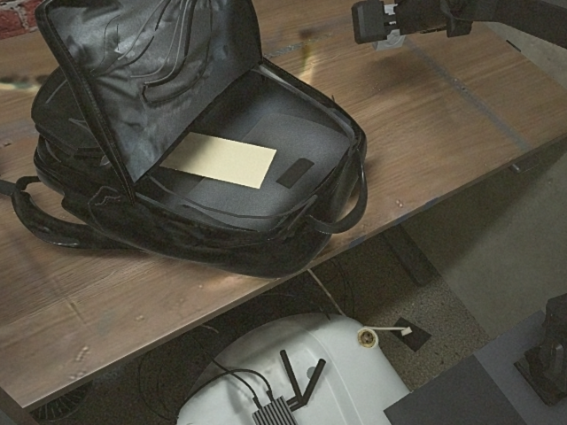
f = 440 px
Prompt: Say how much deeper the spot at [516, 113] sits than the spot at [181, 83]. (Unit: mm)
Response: ~302 mm

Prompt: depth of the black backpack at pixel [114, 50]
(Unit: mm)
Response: ~502 mm

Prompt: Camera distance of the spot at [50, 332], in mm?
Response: ~592 mm

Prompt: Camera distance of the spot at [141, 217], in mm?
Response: ~575 mm

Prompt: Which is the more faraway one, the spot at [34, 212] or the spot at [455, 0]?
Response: the spot at [34, 212]

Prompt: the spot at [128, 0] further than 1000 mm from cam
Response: nope

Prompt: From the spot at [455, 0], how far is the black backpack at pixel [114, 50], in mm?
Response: ~416 mm

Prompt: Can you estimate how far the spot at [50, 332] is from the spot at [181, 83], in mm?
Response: ~377 mm

